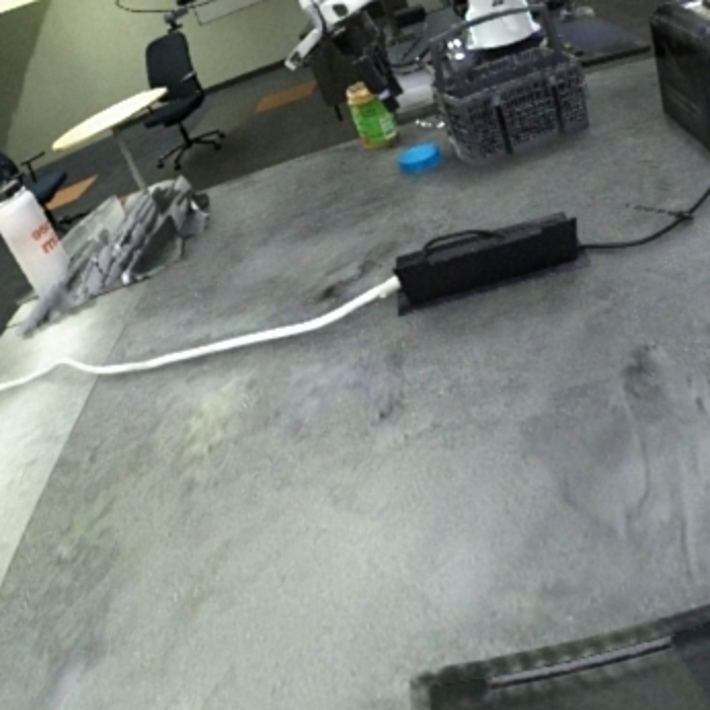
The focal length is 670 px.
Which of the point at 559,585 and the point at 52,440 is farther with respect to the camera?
the point at 52,440

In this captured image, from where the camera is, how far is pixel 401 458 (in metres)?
0.583

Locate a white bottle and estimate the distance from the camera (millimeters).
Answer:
(15, 226), 1101 millimeters

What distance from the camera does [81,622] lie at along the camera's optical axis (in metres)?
0.542

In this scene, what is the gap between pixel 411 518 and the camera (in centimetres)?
52.6

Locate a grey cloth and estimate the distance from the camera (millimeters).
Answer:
(152, 222), 1166 millimeters

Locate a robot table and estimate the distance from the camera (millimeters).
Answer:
(581,42), 1400 millimeters

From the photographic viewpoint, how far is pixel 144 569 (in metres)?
0.574

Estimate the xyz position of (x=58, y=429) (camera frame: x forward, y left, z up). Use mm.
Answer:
(825, 394, -104)

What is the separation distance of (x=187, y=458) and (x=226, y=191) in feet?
2.616

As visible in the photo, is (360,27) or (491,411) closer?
(491,411)

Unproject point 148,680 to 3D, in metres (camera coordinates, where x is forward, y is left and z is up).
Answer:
(0.474, 0.164, -0.262)

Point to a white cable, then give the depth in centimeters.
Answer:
[380, 292], 75.2 centimeters

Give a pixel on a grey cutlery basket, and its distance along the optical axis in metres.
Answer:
(464,113), 0.942 metres

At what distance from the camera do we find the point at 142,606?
1.768 feet

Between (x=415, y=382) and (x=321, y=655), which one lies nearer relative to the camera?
(x=321, y=655)

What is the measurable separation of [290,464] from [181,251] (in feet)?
2.042

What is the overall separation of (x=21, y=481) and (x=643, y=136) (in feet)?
3.297

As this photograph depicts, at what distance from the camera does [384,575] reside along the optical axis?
0.491 metres

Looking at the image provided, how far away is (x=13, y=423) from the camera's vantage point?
0.881 m

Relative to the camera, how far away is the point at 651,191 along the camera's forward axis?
2.571ft

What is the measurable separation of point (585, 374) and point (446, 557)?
218 mm
